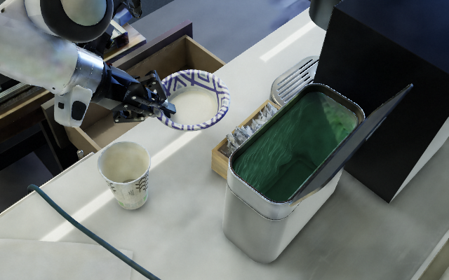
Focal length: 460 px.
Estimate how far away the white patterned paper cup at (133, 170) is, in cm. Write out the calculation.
Real size ≈ 8.4 cm
Edges: (108, 186), (150, 160)
Size in the image = sqrt((150 - 108)^2 + (186 - 160)^2) = 49 px
Distance = focal length * real size / size in the image = 460 * 8.4 / 49 = 78.9 cm
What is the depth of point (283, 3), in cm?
263.5
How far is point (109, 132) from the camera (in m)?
1.17
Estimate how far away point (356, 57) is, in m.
0.73
